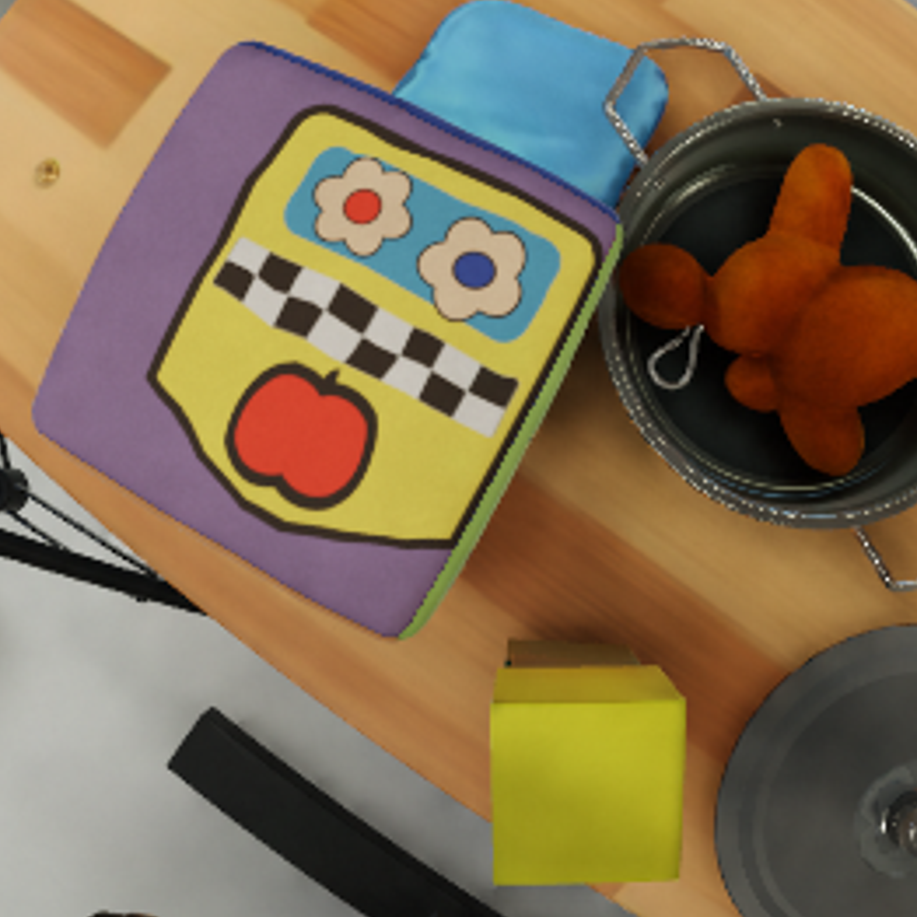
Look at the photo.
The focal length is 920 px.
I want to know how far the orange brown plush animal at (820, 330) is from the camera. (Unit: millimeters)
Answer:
Around 193 mm
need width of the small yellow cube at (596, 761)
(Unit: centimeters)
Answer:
Around 2.8 cm
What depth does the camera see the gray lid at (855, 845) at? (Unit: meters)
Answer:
Around 0.206 m
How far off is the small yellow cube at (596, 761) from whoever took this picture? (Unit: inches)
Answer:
Around 5.1 in
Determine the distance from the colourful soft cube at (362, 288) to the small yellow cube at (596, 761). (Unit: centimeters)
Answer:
Around 8.0 cm
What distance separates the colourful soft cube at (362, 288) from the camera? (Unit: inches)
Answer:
Around 5.4 in
